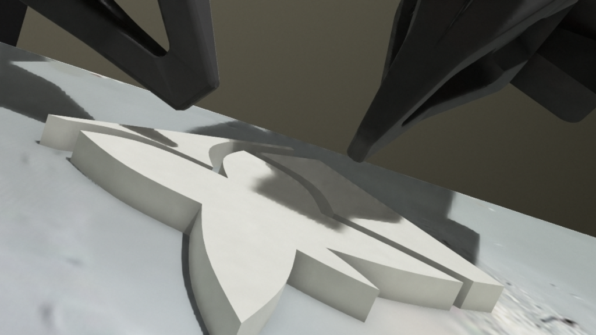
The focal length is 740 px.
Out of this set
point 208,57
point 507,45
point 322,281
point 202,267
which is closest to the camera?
point 202,267

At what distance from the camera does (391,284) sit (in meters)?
0.19

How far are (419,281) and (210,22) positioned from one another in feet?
0.30

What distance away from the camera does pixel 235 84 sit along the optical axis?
74.68 inches

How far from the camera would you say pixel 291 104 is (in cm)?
197.8

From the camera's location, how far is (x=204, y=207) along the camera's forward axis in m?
0.18

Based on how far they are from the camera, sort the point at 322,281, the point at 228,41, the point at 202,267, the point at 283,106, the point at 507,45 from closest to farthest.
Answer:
the point at 202,267 < the point at 322,281 < the point at 507,45 < the point at 228,41 < the point at 283,106

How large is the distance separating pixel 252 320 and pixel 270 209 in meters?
0.06

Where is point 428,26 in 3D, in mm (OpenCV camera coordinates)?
(34, -37, 193)

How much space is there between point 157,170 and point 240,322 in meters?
0.07

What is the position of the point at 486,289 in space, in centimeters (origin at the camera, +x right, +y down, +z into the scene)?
(5.3, 3.4, 20.8)

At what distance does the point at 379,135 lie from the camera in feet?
0.63

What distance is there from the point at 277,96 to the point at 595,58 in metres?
1.73

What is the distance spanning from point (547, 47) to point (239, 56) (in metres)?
1.67

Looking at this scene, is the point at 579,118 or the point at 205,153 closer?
the point at 205,153

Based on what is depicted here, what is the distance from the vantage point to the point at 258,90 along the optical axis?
1.93m

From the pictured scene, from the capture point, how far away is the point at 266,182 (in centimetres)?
21.6

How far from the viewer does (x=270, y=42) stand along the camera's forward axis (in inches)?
74.29

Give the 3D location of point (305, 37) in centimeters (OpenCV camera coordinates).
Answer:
(2.0, -33.6, 191.7)

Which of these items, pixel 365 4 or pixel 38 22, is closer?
pixel 38 22

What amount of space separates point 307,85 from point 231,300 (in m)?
1.85

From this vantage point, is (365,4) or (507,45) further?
(365,4)

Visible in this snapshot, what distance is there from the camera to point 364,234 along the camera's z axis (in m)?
0.21
